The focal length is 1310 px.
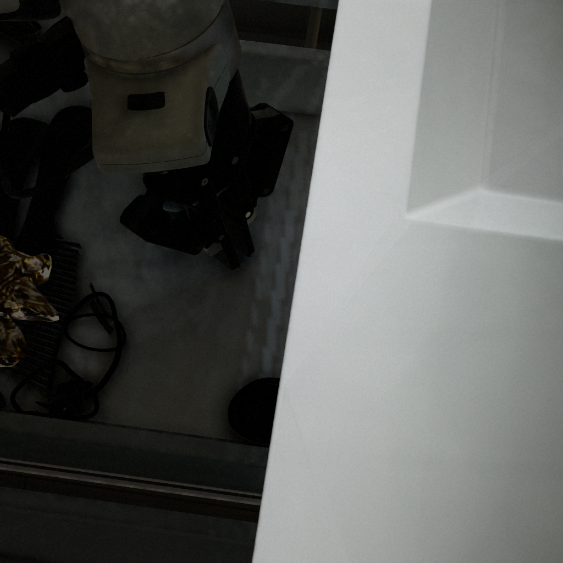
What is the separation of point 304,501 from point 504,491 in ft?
0.303

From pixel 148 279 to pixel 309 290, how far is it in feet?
0.983

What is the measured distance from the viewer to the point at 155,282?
0.916 meters

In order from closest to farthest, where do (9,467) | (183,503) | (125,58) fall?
1. (125,58)
2. (9,467)
3. (183,503)

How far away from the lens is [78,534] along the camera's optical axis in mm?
807

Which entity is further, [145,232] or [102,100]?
[145,232]

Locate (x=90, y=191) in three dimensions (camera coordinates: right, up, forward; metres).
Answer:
(-0.138, 0.065, 0.945)

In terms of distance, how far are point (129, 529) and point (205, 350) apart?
152mm

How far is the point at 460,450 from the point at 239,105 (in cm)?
27.7

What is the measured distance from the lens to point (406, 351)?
2.052ft

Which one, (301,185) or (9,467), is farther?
(301,185)

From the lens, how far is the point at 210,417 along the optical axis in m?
0.876

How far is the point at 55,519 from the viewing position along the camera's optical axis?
795 millimetres

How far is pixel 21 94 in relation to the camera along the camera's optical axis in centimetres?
78.8

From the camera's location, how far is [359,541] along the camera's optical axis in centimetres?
58.8

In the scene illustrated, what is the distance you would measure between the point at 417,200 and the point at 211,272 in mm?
275

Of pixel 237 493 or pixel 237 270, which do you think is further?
pixel 237 270

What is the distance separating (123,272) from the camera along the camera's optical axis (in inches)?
36.18

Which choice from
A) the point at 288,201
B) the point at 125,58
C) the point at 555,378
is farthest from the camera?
the point at 288,201

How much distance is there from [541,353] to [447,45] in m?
0.202

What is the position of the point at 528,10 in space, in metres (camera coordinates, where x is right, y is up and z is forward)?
(0.161, 0.176, 0.851)

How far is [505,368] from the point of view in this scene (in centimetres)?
62.3

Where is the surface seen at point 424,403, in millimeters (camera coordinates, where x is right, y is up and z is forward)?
(67, -58, 615)
